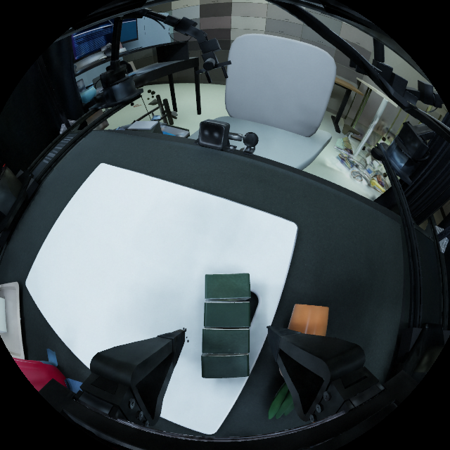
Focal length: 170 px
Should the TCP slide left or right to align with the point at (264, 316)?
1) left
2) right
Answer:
2) right
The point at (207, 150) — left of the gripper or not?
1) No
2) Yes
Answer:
2) Yes
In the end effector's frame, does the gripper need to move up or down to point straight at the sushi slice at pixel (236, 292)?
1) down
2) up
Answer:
2) up
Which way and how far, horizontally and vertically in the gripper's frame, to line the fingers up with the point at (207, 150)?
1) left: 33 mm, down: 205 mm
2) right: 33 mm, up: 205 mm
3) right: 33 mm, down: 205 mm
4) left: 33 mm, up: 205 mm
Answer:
4) left: 33 mm, up: 205 mm
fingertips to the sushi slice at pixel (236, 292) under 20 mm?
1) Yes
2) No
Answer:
2) No
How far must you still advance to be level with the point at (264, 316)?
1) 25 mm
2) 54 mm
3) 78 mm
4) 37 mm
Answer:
4) 37 mm
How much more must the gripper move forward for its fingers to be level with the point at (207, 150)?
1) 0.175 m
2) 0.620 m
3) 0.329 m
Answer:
1) 0.175 m
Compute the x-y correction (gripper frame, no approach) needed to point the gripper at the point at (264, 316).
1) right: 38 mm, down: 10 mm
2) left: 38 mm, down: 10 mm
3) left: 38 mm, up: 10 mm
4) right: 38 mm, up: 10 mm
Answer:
1) right: 38 mm, down: 10 mm
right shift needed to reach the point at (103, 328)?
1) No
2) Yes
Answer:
1) No
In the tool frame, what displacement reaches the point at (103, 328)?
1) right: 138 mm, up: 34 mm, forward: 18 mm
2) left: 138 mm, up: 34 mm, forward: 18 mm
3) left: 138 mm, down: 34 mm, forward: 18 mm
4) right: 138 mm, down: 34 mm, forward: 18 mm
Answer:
3) left: 138 mm, down: 34 mm, forward: 18 mm
